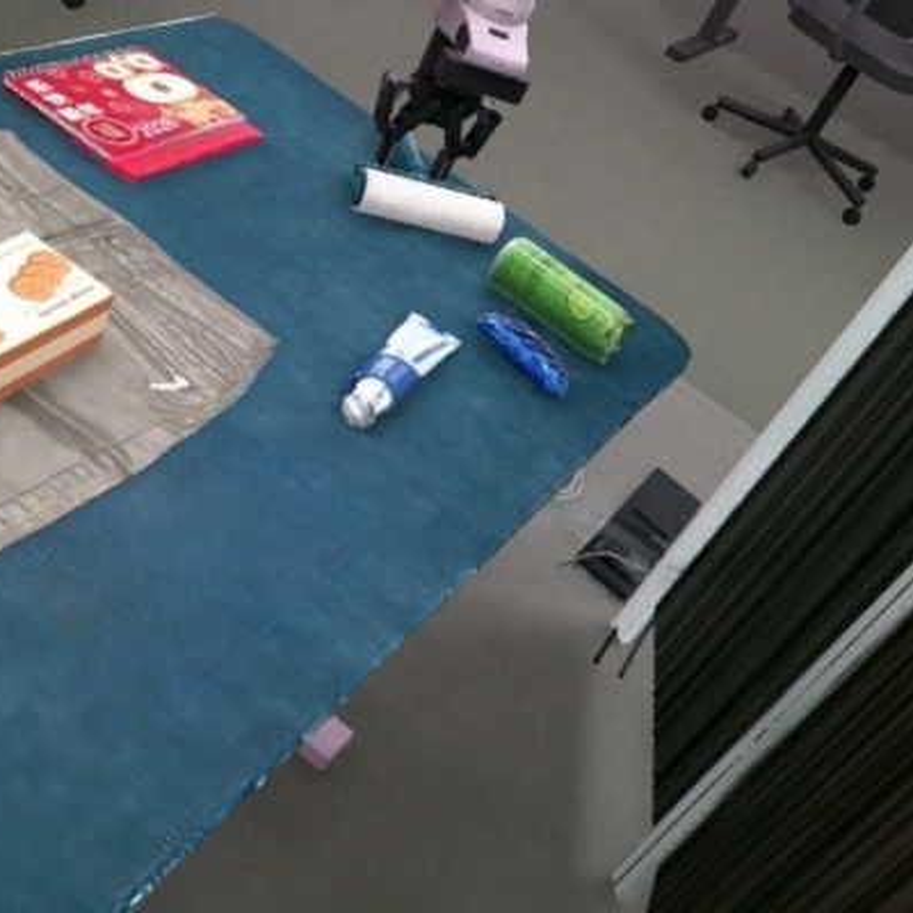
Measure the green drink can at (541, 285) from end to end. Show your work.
True span ≈ 15.5 cm
Edge pixels: (498, 253), (621, 344)
Span in the image = √((621 - 498)² + (344 - 253)²) = 153 px
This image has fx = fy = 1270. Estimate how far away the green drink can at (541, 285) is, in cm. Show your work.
Distance = focal length × true span / span in the image = 1270 × 15.5 / 153 = 128.7 cm
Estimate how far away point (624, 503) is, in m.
2.415
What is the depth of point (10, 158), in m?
1.141
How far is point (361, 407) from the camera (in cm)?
103.8
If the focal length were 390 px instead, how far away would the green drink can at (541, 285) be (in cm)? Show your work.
Distance = focal length × true span / span in the image = 390 × 15.5 / 153 = 39.5 cm
